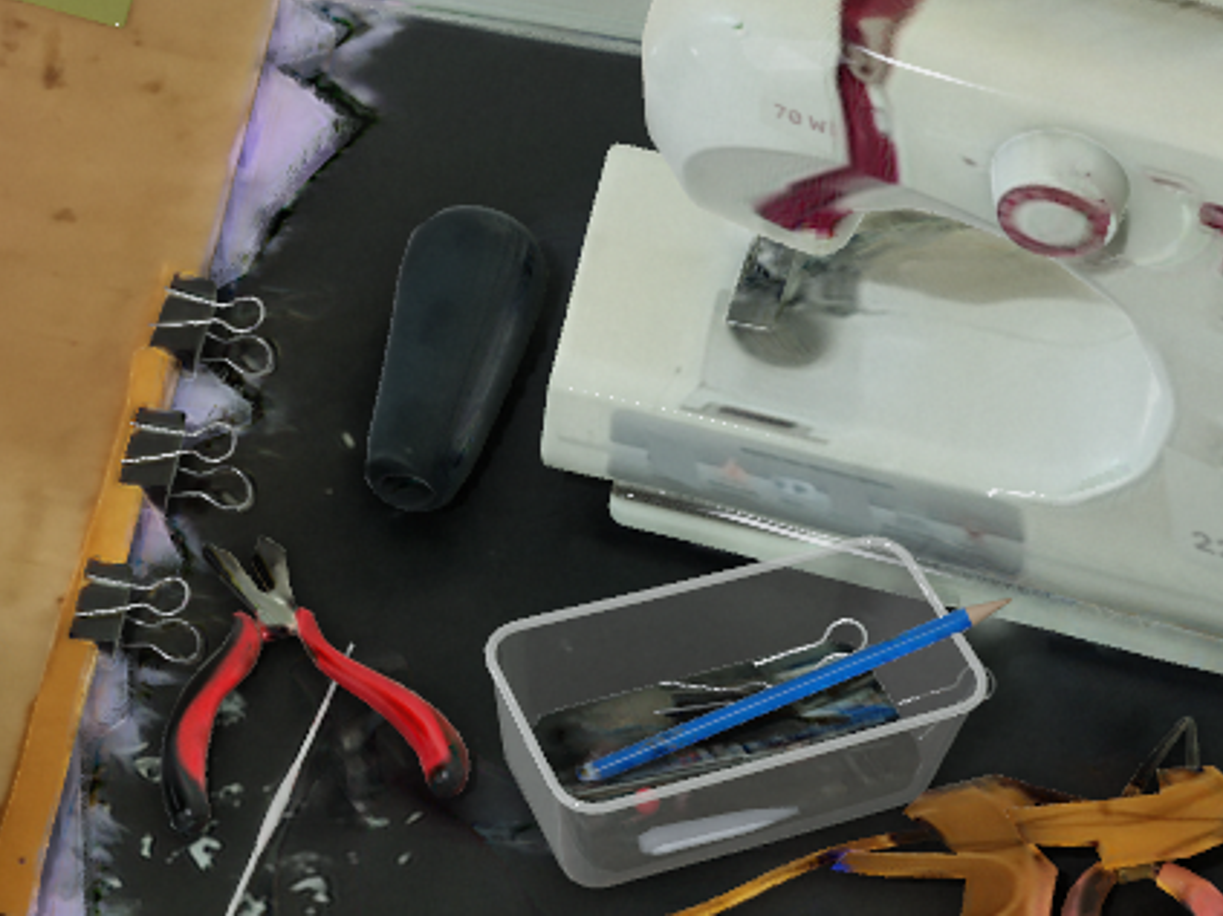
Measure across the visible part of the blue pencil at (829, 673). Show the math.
Actual size ≈ 15.5 cm
Endpoints: (578, 778), (1011, 599)
Size in the image = √((1011 − 578)² + (778 − 599)²) = 469 px
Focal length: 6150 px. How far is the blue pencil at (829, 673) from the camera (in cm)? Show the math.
Depth = focal length × actual size ÷ size in the image = 6150 × 15.5 ÷ 469 = 203.3 cm
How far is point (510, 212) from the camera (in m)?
2.236
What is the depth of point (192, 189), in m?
2.206
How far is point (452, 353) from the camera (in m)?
2.135
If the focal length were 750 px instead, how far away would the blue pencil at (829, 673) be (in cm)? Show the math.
Depth = focal length × actual size ÷ size in the image = 750 × 15.5 ÷ 469 = 24.8 cm
